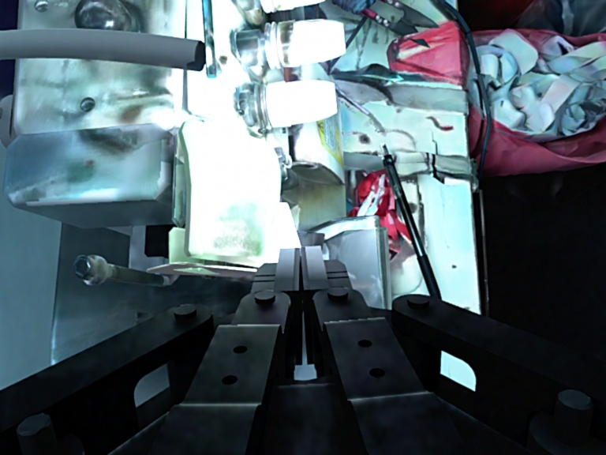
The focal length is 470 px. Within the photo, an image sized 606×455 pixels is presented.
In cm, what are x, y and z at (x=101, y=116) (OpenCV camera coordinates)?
(-9.0, -4.9, 21.1)

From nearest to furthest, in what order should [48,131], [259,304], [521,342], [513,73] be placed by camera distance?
[521,342], [259,304], [48,131], [513,73]

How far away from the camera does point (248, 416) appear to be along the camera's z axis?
6.3 centimetres

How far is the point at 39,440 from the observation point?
74 millimetres

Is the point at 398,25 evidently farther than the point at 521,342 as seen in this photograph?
Yes

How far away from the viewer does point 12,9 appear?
1.297 ft

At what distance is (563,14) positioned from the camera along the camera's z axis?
0.672m

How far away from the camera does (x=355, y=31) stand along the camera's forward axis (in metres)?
0.421

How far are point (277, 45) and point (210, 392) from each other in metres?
0.187

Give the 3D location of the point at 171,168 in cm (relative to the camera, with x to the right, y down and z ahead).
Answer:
(-5.7, -2.5, 20.5)

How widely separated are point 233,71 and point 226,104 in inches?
0.76

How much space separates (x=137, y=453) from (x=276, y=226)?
0.148m

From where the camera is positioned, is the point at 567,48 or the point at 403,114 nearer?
the point at 403,114

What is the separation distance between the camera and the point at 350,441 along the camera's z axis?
2.75 inches

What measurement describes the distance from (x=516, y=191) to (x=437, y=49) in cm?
78.6

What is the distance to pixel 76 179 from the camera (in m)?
0.206

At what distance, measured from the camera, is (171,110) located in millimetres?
209

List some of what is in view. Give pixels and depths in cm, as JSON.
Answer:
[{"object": "thread snips", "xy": [405, 24], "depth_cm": 41.6}, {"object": "white machine cover", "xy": [230, 204], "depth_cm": 18.6}, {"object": "dark cable", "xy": [458, 15], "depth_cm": 40.8}, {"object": "black pen", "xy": [391, 175], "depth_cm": 38.9}, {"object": "white tension knob", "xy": [282, 114], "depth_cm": 21.9}]
